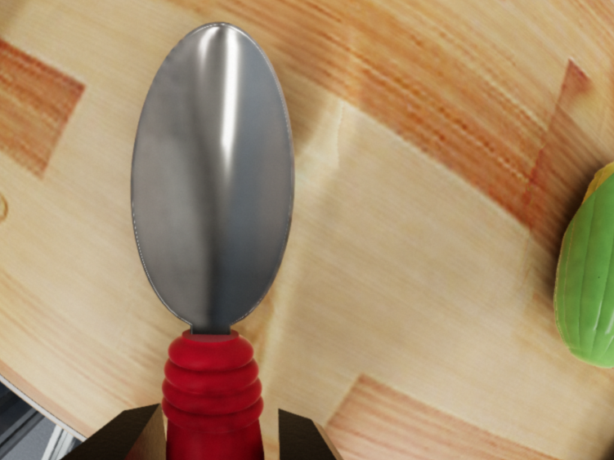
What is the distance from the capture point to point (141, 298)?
0.10 meters

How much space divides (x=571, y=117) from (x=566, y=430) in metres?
0.12

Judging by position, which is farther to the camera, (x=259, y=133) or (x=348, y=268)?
(x=348, y=268)

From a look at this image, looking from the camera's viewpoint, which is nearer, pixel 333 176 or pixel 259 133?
pixel 259 133

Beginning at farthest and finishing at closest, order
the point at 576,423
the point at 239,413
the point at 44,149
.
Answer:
the point at 576,423 > the point at 44,149 > the point at 239,413

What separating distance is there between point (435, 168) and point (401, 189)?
0.041ft

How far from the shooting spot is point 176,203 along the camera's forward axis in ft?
0.23

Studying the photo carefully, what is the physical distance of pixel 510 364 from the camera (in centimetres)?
11.3

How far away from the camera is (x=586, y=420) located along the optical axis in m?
0.12

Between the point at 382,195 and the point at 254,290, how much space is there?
0.05m

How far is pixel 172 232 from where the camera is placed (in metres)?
0.07

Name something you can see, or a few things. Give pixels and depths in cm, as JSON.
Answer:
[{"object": "spoon", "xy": [203, 274], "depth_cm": 7.0}]

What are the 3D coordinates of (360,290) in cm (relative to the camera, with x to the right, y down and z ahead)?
(1.5, 1.7, 10.6)

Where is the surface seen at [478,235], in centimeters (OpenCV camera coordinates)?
(5.1, 0.2, 10.8)

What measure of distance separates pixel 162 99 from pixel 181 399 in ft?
0.18

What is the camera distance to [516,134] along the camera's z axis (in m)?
0.11

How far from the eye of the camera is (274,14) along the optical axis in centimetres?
9.8

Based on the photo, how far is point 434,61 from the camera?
4.08 inches
